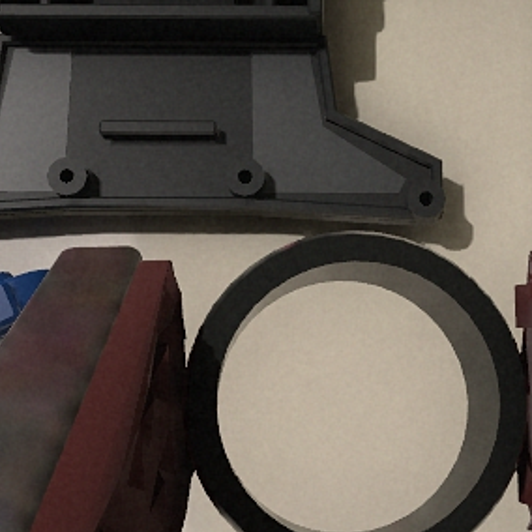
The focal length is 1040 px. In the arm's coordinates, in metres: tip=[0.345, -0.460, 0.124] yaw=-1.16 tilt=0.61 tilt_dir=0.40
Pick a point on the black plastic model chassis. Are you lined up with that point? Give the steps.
Black plastic model chassis: pixel (64, 103)
Where the gripper would land if lowered straight down: (343, 425)
Error right in the image ≈ -0.037 m
Error up in the image ≈ 0.045 m
Image right, in the arm's axes = (cos(yaw), sin(yaw)) = (cos(-1.16), sin(-1.16)) = (0.399, -0.917)
Image up, in the arm's axes = (-sin(yaw), cos(yaw)) = (0.917, 0.399)
Move = error right * image right + error up * image up = -0.037 * (0.399, -0.917) + 0.045 * (0.917, 0.399) = (0.027, 0.052) m
Goal = tip + move = (0.345, -0.460) + (0.027, 0.052) = (0.372, -0.408) m
Length of the move = sqrt(0.027^2 + 0.052^2) = 0.059 m
Lined up (within 0.02 m)? 0.059 >= 0.02, so no
